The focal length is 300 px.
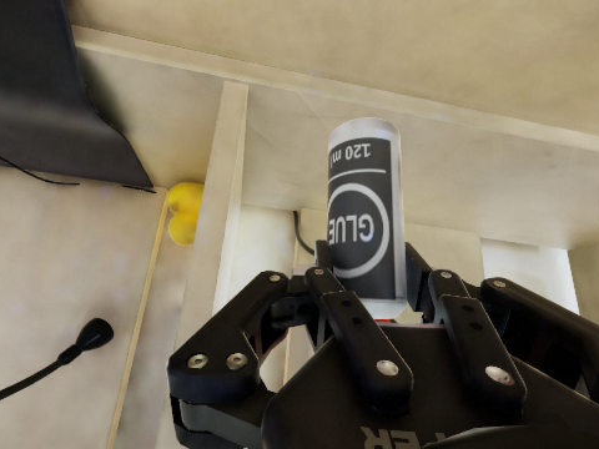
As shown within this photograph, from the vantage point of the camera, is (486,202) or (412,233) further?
(412,233)

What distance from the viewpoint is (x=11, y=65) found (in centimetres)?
19.7

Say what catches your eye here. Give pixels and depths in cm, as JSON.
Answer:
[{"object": "glue bottle", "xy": [382, 260], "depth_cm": 14.0}]

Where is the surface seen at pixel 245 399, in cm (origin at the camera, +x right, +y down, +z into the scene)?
(-1.4, 4.5, 7.6)

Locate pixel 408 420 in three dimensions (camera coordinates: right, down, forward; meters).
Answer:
(0.024, 0.044, 0.066)

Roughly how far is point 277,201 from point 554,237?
1.474ft

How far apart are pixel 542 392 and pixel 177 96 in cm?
26.4

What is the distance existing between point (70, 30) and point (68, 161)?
0.702 ft

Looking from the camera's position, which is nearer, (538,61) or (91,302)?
(538,61)

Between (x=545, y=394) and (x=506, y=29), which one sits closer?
(x=545, y=394)

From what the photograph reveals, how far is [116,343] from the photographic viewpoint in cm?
34.5

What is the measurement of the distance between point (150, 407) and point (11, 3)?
1.376ft

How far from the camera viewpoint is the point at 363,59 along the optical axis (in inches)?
8.20

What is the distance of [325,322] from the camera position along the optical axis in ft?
0.328

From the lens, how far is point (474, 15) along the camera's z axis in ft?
0.575

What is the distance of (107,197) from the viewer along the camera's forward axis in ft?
1.276

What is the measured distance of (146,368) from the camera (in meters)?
0.387

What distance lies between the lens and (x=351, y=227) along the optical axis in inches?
5.77
